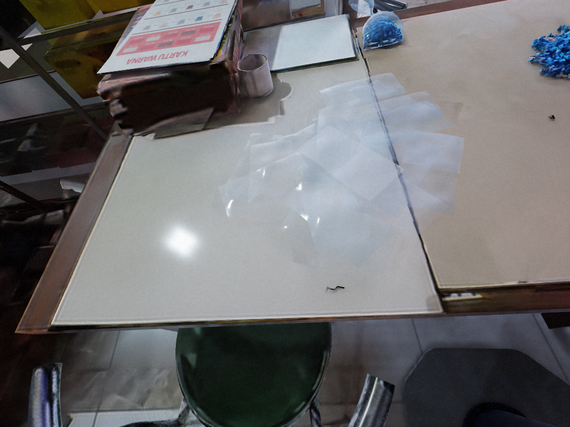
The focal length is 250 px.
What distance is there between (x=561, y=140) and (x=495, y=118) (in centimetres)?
8.3

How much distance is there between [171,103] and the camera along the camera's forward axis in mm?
458

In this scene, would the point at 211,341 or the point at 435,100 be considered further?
the point at 211,341

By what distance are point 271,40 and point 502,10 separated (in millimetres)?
492

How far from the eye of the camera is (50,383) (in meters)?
0.34

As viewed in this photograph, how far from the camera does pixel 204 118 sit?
48.7 centimetres

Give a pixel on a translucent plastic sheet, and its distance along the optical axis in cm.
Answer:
(375, 174), 33.4 cm

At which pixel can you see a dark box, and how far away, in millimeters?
[226,90], 441 millimeters

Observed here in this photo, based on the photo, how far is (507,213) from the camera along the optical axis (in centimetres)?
29.9

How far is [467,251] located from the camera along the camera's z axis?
284 mm

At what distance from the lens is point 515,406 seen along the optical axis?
727 millimetres

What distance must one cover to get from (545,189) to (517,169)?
3.9cm

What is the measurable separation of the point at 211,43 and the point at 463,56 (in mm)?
459

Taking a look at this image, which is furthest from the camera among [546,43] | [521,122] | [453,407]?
[453,407]

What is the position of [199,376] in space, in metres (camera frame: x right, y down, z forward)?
(-0.178, 0.339, 0.516)

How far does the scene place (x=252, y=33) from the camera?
63.0 centimetres

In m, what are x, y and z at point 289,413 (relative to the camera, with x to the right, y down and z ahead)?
(0.009, 0.379, 0.467)

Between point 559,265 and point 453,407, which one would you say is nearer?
point 559,265

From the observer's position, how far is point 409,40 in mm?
515
